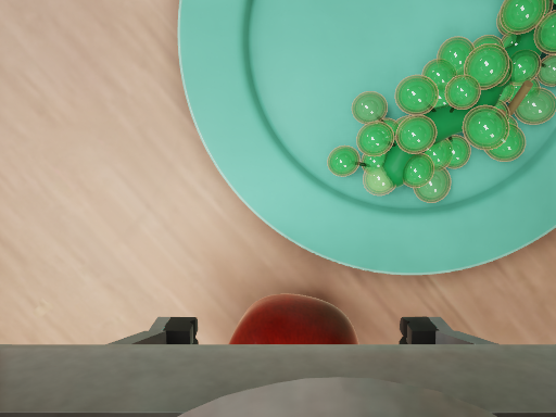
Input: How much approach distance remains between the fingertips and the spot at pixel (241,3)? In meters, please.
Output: 0.08
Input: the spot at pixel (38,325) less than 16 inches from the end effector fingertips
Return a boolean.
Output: true
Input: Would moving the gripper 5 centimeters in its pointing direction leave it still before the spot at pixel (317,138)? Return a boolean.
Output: true
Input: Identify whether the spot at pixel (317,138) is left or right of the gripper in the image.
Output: right
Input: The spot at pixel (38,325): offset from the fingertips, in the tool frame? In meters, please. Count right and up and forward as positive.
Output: [-0.14, -0.03, 0.09]
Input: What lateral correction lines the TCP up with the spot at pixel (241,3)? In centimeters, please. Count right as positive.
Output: -3
